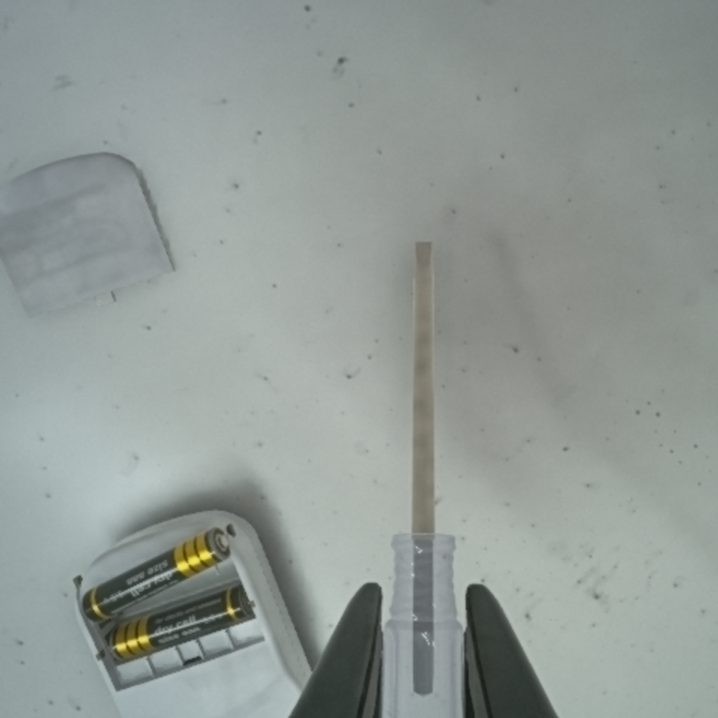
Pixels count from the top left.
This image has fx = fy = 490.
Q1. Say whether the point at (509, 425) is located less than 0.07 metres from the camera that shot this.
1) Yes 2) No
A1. 2

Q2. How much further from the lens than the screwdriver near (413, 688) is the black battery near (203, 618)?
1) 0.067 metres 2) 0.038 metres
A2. 1

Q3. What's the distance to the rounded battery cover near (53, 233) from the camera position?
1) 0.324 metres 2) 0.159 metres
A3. 2

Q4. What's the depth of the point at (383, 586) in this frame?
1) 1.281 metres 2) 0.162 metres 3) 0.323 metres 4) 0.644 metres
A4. 2

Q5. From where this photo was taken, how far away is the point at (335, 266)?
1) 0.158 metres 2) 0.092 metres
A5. 1

